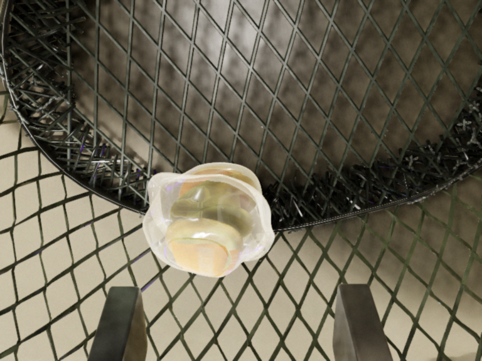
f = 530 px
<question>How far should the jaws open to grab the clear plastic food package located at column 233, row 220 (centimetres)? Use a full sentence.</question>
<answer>The width across the clear plastic food package located at column 233, row 220 works out to 3.8 centimetres.</answer>
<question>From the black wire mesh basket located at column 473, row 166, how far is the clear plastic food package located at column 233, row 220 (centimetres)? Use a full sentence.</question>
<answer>Measured point to point, the black wire mesh basket located at column 473, row 166 and the clear plastic food package located at column 233, row 220 are 7.7 centimetres apart.</answer>
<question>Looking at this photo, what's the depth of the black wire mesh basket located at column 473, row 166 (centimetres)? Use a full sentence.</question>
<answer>From where the picture was taken, the black wire mesh basket located at column 473, row 166 is about 16.4 centimetres away.</answer>
